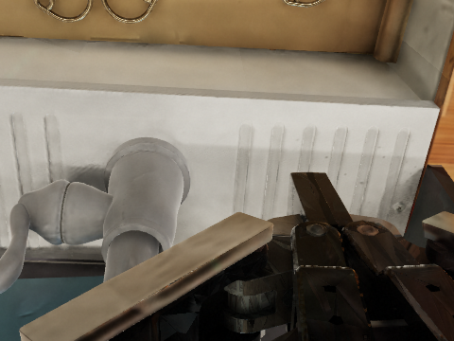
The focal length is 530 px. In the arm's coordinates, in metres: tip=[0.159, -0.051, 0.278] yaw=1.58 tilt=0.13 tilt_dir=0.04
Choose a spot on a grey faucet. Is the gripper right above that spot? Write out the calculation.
Grey faucet: pixel (161, 183)
Going straight down, the gripper lands at: (250, 21)
Offset right in the picture ≈ -0.054 m
Offset up in the picture ≈ -0.051 m
Picture right, in the arm's axes = (cos(yaw), sin(yaw)) = (cos(1.58), sin(1.58)) = (-0.009, 1.000)
Picture up, in the arm's axes = (-sin(yaw), cos(yaw)) = (-1.000, -0.009)
Move = offset right · picture right + offset up · picture up = -0.054 · (-0.009, 1.000) + (-0.051) · (-1.000, -0.009) = (0.051, -0.054) m
Target = tip + move = (0.159, -0.051) + (0.051, -0.054) = (0.210, -0.105) m
Distance to move = √(0.051² + (-0.054)²) = 0.074 m
Lined up (within 0.02 m)? 0.074 ≥ 0.02, so no
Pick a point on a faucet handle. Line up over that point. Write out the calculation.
Faucet handle: pixel (23, 214)
Going straight down, the gripper lands at: (250, 21)
Offset right in the picture ≈ -0.121 m
Offset up in the picture ≈ -0.054 m
Picture right, in the arm's axes = (cos(yaw), sin(yaw)) = (cos(1.58), sin(1.58)) = (-0.009, 1.000)
Picture up, in the arm's axes = (-sin(yaw), cos(yaw)) = (-1.000, -0.009)
Move = offset right · picture right + offset up · picture up = -0.121 · (-0.009, 1.000) + (-0.054) · (-1.000, -0.009) = (0.055, -0.121) m
Target = tip + move = (0.159, -0.051) + (0.055, -0.121) = (0.214, -0.172) m
Distance to move = √(0.055² + (-0.121)²) = 0.133 m
Lined up before the move (within 0.02 m)? 0.133 ≥ 0.02, so no
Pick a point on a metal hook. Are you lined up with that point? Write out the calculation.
Metal hook: pixel (46, 8)
Going straight down, the gripper lands at: (250, 21)
Offset right in the picture ≈ -0.138 m
Offset up in the picture ≈ 0.009 m
Picture right, in the arm's axes = (cos(yaw), sin(yaw)) = (cos(1.58), sin(1.58)) = (-0.009, 1.000)
Picture up, in the arm's axes = (-sin(yaw), cos(yaw)) = (-1.000, -0.009)
Move = offset right · picture right + offset up · picture up = -0.138 · (-0.009, 1.000) + 0.009 · (-1.000, -0.009) = (-0.008, -0.138) m
Target = tip + move = (0.159, -0.051) + (-0.008, -0.138) = (0.151, -0.189) m
Distance to move = √((-0.008)² + (-0.138)²) = 0.138 m
Lined up (within 0.02 m)? 0.138 ≥ 0.02, so no
